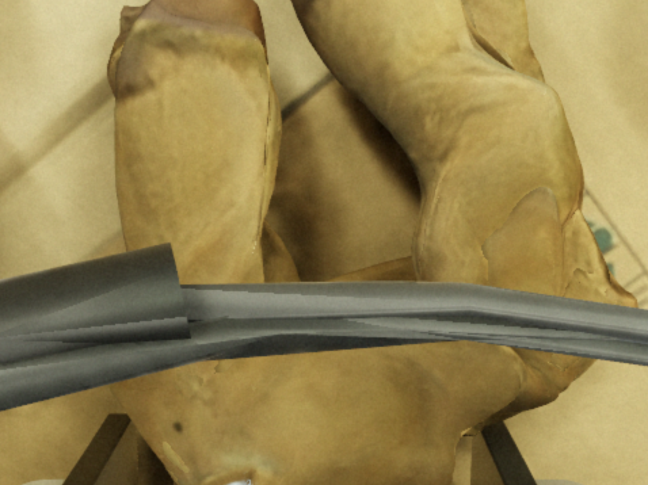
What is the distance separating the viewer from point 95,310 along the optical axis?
6.6 centimetres

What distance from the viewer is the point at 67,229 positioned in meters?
0.180

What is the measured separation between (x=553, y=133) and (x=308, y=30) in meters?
0.052

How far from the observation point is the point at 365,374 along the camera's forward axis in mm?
145

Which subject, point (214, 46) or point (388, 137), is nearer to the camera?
point (214, 46)

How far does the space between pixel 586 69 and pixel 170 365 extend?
0.139 meters

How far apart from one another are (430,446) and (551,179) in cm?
5.8

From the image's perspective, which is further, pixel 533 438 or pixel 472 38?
pixel 533 438

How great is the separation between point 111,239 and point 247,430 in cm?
6.7

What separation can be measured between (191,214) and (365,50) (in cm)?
4.6

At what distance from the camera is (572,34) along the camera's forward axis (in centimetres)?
17.0

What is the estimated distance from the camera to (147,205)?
13.9cm

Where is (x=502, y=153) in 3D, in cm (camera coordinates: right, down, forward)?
(3.4, -1.7, 13.6)

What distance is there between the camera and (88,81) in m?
0.172

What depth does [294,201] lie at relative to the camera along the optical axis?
17.8cm

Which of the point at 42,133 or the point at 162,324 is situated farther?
the point at 42,133

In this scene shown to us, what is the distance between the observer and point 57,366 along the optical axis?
0.064m

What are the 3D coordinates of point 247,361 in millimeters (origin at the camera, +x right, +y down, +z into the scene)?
(-15, 24, 142)

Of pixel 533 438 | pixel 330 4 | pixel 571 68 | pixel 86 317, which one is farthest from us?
pixel 533 438

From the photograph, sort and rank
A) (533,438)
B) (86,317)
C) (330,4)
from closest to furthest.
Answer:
(86,317) → (330,4) → (533,438)

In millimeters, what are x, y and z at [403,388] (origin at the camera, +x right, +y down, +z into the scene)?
(16, 30, 147)

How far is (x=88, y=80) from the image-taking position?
171 millimetres
